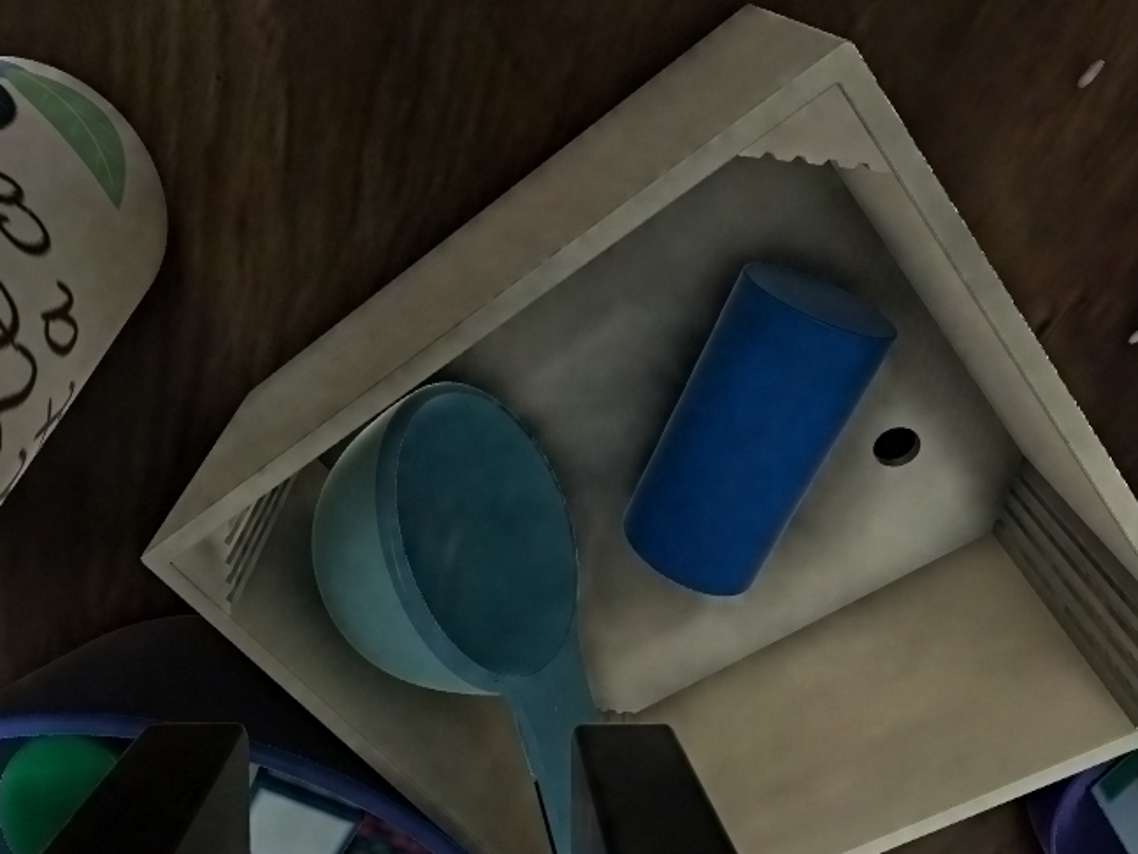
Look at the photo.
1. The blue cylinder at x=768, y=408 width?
roughly 2.9 centimeters
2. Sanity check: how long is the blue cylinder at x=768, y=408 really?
Estimated 6.5 centimeters.
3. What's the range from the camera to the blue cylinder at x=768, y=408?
Approximately 16.4 centimeters.
